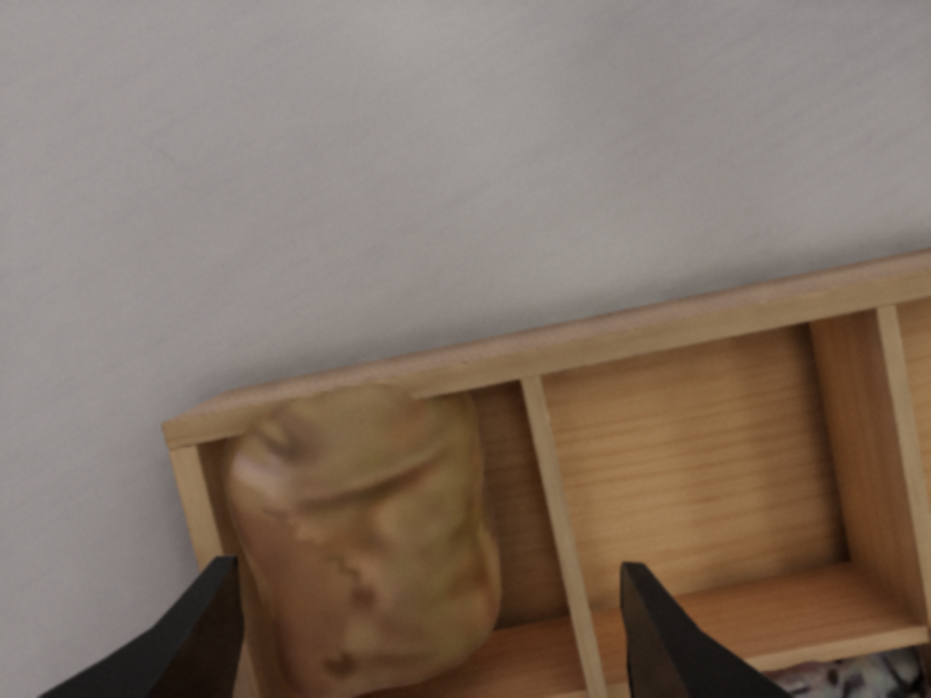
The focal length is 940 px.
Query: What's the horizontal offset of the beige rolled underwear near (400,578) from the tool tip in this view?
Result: left: 0.8 centimeters
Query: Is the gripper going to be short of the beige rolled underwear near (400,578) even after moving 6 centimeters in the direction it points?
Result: no
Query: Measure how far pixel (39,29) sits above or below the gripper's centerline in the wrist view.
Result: up: 11.8 centimeters
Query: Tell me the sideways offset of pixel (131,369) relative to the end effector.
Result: left: 8.2 centimeters
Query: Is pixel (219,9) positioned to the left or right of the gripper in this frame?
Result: left
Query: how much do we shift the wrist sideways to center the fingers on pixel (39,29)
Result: left: 10.2 centimeters
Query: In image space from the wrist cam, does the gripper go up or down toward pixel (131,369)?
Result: up
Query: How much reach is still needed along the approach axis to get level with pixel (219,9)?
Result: 9.6 centimeters
